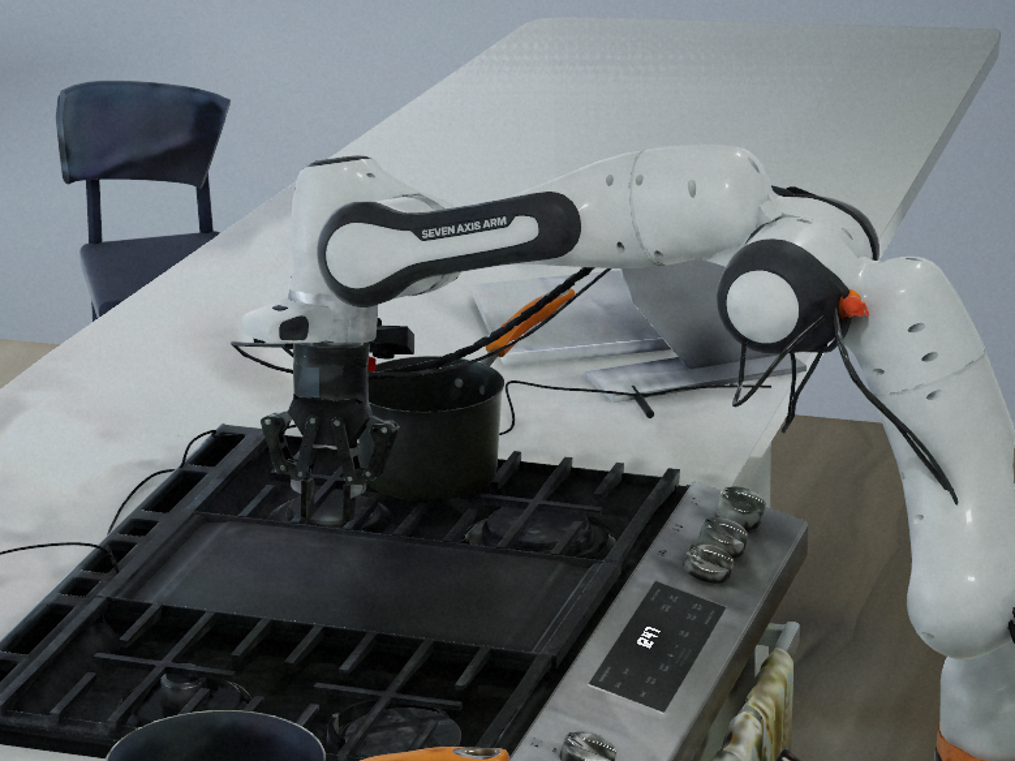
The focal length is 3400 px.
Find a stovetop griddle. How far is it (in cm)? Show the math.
Location: (409, 589)
Edges: (131, 559), (592, 615)
Size in the image = sqrt((592 - 131)^2 + (615 - 559)^2) = 464 px
True size ≈ 50.0 cm
Distance = focal length * true size / size in the image = 3400 * 50.0 / 464 = 366.4 cm
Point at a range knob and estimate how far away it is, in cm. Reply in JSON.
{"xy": [752, 506], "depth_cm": 371.0}
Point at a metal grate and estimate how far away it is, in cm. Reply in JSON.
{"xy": [256, 633], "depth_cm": 340.4}
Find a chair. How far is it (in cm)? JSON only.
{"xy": [120, 263], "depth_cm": 531.3}
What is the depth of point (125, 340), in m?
4.278
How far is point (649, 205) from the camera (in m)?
3.108
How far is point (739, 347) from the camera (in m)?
4.097
